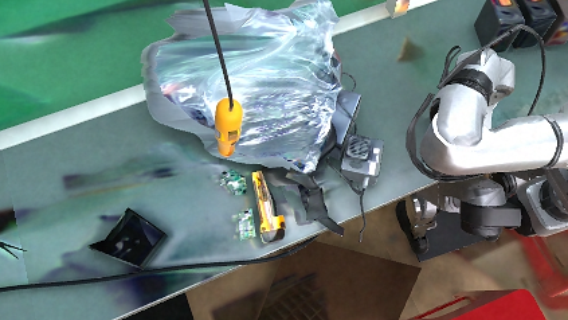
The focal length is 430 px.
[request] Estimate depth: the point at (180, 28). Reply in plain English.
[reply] Depth: 69.3 cm.
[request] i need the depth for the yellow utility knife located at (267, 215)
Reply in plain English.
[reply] It's about 80.0 cm away.
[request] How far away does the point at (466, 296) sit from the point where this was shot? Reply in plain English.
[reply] Around 126.3 cm.
